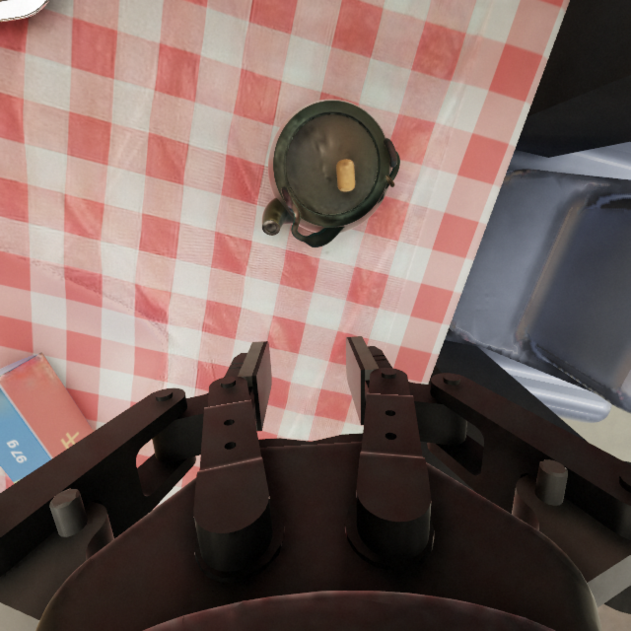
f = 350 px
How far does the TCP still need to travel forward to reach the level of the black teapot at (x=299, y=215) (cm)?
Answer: 10.0cm.
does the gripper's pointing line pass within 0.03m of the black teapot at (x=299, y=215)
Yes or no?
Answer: No.
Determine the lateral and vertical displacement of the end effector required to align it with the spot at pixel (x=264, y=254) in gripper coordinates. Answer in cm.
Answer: 3.4cm to the left / 2.9cm up.
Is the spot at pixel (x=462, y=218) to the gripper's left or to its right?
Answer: Right.
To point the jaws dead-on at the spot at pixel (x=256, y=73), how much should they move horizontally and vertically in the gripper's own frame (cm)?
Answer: 3.4cm to the left / 16.2cm up.
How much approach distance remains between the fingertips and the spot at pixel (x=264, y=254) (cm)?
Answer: 16.2cm.
